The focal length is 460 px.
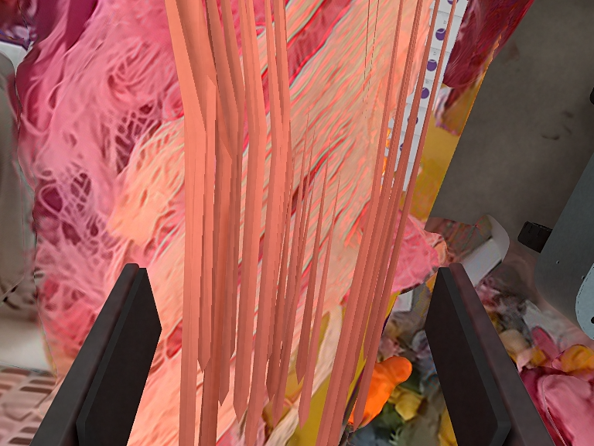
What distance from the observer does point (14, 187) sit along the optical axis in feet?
1.361

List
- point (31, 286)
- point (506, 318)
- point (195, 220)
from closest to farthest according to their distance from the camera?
1. point (195, 220)
2. point (31, 286)
3. point (506, 318)

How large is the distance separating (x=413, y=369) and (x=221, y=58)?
101.6 cm

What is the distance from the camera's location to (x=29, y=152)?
397mm

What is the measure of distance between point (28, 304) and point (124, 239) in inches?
7.25

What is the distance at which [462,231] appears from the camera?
3.350 ft

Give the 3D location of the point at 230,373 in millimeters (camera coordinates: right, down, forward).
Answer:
(-62, 141, 428)

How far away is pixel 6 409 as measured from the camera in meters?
0.414

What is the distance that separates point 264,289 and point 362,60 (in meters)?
0.241

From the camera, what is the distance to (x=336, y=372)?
169 mm

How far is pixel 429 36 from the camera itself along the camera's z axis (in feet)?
0.502

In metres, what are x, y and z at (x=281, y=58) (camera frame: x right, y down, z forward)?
(-0.006, -0.061, 0.169)

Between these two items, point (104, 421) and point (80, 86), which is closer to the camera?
point (104, 421)

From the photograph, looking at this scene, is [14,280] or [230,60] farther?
[14,280]

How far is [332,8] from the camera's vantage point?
33.5 centimetres

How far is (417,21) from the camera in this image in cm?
15.7

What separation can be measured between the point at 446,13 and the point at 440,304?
30.8 cm
